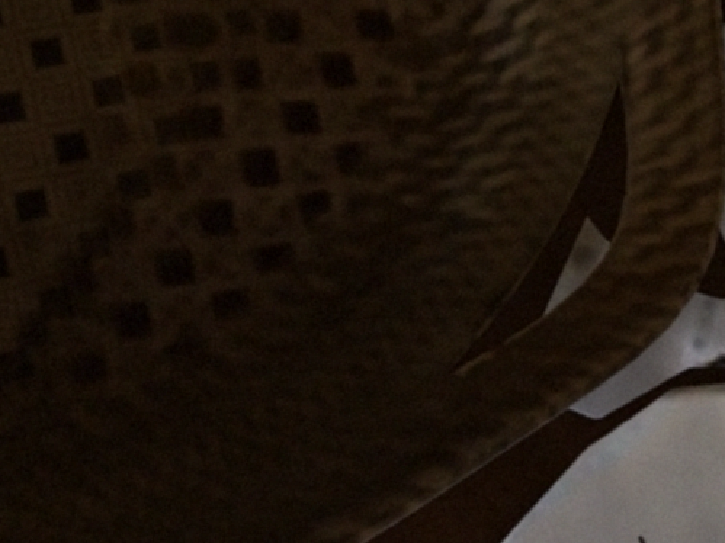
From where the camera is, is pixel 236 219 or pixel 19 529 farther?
pixel 236 219

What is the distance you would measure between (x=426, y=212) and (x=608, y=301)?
0.184 feet

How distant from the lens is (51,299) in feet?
1.108

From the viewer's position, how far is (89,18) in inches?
14.20

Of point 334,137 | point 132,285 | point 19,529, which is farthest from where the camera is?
point 334,137

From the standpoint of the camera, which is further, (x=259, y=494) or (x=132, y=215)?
(x=132, y=215)

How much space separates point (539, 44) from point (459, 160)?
4.1cm

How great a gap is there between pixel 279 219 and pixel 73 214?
5.5 cm

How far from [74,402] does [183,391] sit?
2.7 cm

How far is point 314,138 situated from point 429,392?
0.088m

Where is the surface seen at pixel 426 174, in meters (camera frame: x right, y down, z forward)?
(0.017, -0.026, 0.364)

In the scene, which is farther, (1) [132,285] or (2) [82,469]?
(1) [132,285]

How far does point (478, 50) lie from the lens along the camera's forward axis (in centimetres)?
38.0

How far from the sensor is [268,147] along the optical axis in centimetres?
36.5

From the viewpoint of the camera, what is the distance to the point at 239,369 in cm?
33.2

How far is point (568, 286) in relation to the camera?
379mm

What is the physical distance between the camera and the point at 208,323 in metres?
0.343

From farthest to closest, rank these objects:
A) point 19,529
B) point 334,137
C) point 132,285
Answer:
point 334,137 > point 132,285 > point 19,529

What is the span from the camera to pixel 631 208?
345 millimetres

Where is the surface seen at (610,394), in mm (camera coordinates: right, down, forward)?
(69, 34, 373)

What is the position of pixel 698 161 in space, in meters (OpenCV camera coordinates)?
(0.086, -0.028, 0.346)

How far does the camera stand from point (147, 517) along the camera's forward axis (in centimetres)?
29.6

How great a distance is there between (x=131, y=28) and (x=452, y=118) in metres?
0.092
